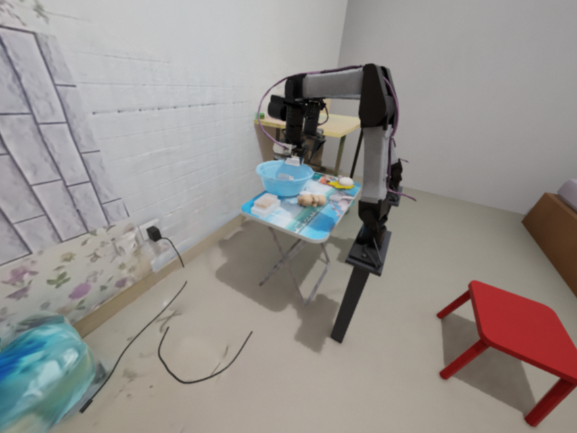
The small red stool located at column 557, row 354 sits 0.69 meters from the camera.
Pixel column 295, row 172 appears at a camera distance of 1.04 meters.
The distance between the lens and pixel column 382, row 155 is 0.53 meters.
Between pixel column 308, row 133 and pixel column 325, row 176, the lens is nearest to pixel column 308, row 133.
